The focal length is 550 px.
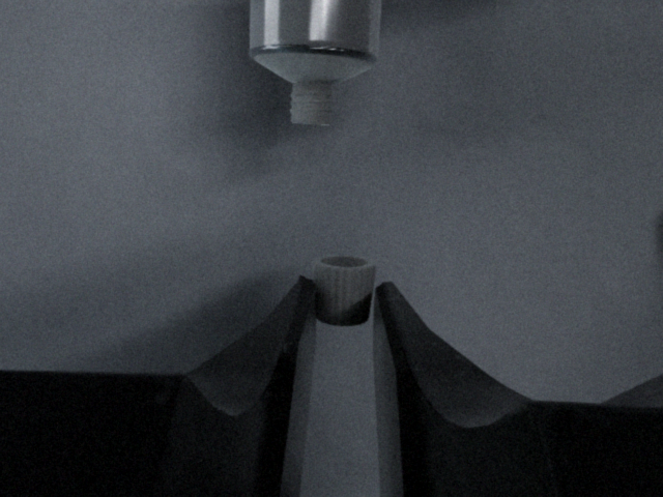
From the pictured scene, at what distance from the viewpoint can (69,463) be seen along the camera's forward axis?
3.3 centimetres

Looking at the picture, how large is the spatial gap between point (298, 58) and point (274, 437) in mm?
88

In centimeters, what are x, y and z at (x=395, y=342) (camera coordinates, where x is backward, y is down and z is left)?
(-10.3, 1.7, -1.2)

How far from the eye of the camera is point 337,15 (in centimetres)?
12.9

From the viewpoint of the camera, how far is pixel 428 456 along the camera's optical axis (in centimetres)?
7.6

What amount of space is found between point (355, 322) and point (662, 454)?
0.108m

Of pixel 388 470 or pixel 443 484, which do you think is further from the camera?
pixel 388 470

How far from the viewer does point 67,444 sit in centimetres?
3.4

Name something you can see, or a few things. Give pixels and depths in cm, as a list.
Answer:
- ribbed tube cap [346,295]: 13.9 cm

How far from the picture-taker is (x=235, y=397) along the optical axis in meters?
0.075

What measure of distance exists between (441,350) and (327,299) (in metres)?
0.047

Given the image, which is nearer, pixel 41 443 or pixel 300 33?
pixel 41 443

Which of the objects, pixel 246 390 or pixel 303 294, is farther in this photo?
pixel 303 294

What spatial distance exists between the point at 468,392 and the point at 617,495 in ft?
0.155

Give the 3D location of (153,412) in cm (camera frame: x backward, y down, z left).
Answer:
(-3.5, 1.0, 1.1)

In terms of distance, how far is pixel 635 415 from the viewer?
0.117ft

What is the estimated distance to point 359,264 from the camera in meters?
0.149

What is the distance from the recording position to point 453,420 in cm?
6.2
